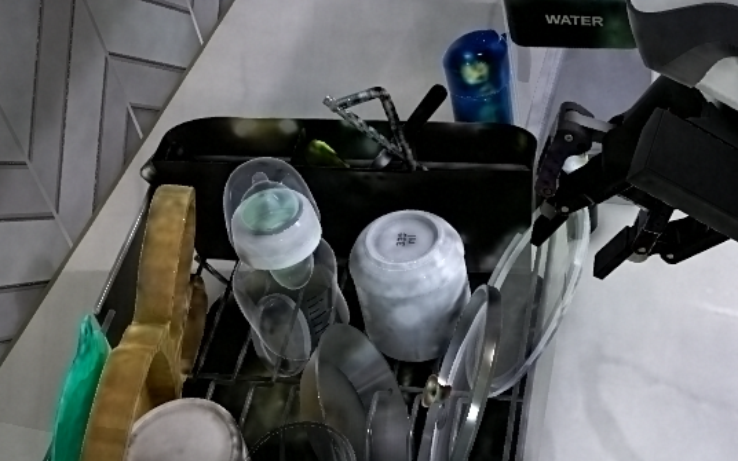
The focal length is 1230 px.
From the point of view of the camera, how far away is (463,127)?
930mm

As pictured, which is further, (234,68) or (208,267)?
(234,68)

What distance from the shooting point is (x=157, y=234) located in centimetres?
82.6

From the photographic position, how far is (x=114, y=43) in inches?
45.98

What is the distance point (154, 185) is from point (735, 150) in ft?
1.62

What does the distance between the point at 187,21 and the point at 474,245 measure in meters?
0.49

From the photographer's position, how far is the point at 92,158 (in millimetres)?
1158

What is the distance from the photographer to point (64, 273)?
1.12m

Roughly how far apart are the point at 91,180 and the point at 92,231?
0.05 metres

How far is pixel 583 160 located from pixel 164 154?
33.4 cm

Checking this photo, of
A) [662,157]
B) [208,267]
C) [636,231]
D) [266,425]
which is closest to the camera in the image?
[662,157]

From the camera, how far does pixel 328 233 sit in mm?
971

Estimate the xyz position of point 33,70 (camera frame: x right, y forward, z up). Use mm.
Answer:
(-283, 1058, 135)

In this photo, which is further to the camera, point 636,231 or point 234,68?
point 234,68

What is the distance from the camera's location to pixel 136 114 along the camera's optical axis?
1220 mm

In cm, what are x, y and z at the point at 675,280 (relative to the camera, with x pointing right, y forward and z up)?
(25.0, 99.6, -4.0)

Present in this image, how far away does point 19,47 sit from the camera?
3.403ft
